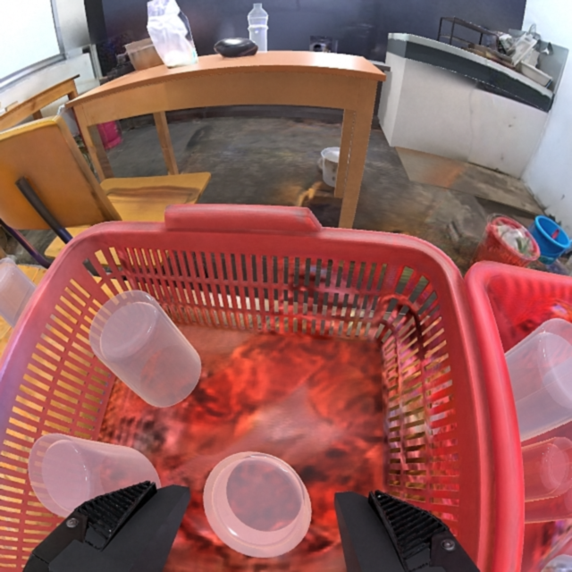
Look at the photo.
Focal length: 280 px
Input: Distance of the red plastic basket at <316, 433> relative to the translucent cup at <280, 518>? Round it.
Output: 11 cm
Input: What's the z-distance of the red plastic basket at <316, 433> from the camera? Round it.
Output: 20 cm
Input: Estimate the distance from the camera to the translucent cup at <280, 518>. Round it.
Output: 9 cm
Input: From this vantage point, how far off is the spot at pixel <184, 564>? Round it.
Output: 12 cm
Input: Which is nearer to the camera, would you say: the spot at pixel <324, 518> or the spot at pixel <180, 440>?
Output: the spot at pixel <324, 518>
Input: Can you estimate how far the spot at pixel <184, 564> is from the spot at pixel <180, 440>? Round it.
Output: 11 cm
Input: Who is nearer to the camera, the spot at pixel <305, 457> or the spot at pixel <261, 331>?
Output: the spot at pixel <305, 457>
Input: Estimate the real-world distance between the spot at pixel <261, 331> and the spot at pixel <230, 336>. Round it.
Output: 3 cm
